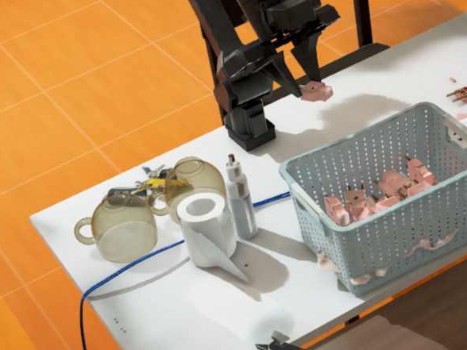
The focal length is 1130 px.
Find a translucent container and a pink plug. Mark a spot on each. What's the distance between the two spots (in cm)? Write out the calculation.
Translucent container: pixel (119, 225), depth ≈ 168.6 cm
Pink plug: pixel (310, 91), depth ≈ 162.0 cm
Gap in the image plane ≈ 34.4 cm
Depth gap = 168.6 - 162.0 = 6.6 cm
Distance = √(gap in the image plane² + depth gap²) = √(34.4² + 6.6²) = 35.0 cm
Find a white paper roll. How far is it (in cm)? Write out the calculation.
Pixel: (218, 233)
Edge pixels: (187, 249), (234, 235)
Size in the image = √((234 - 187)² + (249 - 235)²) = 49 px
Real size ≈ 7.4 cm
Distance from the camera = focal length · real size / size in the image = 1130 · 7.4 / 49 = 170.7 cm
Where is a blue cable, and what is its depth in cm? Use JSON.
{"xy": [80, 315], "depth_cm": 168.7}
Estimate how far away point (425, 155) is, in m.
1.726
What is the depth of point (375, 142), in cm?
167.0
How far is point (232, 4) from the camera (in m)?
2.351
